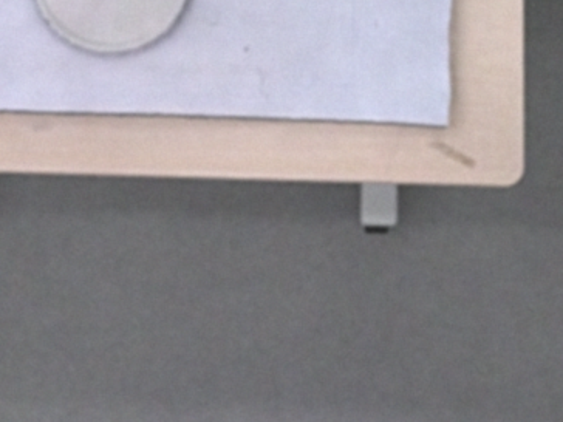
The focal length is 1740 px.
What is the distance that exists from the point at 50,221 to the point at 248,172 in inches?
27.48

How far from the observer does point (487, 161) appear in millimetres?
2355

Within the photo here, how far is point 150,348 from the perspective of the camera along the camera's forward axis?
291.2 cm

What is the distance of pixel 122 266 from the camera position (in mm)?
2934

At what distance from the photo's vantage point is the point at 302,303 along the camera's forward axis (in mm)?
2935

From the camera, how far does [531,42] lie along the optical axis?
3.030m

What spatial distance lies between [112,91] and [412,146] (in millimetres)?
409

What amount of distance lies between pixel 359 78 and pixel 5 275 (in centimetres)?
85.8

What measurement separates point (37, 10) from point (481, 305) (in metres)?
0.996

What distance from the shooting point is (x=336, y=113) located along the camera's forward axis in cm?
233.7

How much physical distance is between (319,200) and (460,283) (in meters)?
0.278

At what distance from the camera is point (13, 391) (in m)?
2.891

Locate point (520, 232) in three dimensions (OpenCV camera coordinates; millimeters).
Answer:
(408, 37, 2971)

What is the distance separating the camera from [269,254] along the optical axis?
2947mm

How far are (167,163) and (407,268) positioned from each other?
0.734m

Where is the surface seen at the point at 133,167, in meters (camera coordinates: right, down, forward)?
(-0.197, -0.058, 2.334)

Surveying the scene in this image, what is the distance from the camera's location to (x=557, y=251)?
296.8cm

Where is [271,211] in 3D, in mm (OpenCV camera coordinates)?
(-17, 0, 2960)
